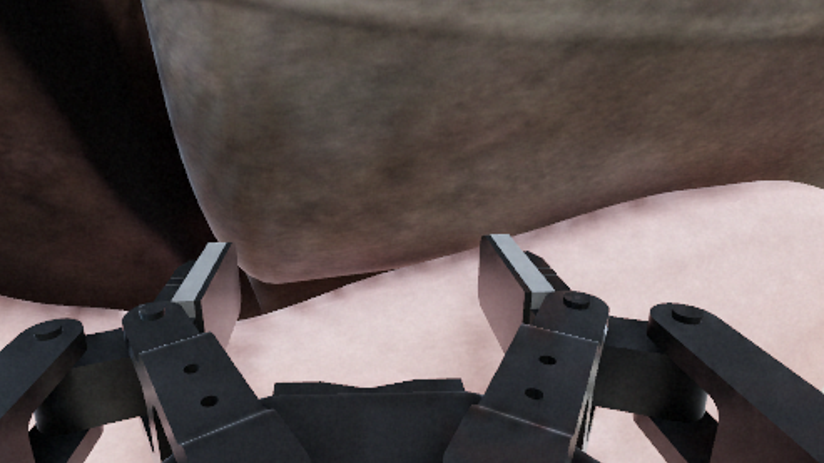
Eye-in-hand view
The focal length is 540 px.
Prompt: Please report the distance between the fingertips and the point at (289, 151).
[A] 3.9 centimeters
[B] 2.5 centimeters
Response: A

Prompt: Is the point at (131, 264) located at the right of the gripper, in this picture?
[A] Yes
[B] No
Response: B

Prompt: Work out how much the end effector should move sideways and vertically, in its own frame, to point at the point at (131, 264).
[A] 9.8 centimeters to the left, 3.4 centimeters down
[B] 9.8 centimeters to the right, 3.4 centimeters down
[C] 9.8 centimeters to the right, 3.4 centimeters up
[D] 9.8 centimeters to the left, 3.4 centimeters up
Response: A

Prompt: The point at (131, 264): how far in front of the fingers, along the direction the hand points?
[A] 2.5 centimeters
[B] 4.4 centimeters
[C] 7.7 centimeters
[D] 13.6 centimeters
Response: C

